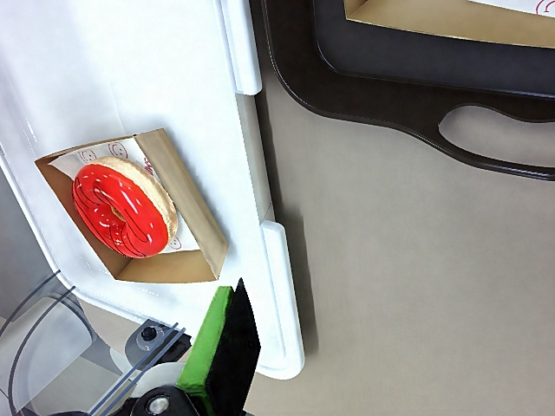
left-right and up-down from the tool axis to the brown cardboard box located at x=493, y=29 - right: 38 mm, up: 48 mm
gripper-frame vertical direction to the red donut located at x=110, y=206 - down
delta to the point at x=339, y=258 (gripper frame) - left: 31 mm, down: 140 mm, forward: 204 mm
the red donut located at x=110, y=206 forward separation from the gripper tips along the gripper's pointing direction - 251 mm
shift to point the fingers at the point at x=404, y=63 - right: 4 mm, up: 18 mm
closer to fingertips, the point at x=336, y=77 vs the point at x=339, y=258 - the point at x=336, y=77
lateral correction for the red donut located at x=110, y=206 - left
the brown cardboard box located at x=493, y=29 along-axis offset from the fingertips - 113 mm
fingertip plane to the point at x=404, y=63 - 163 mm
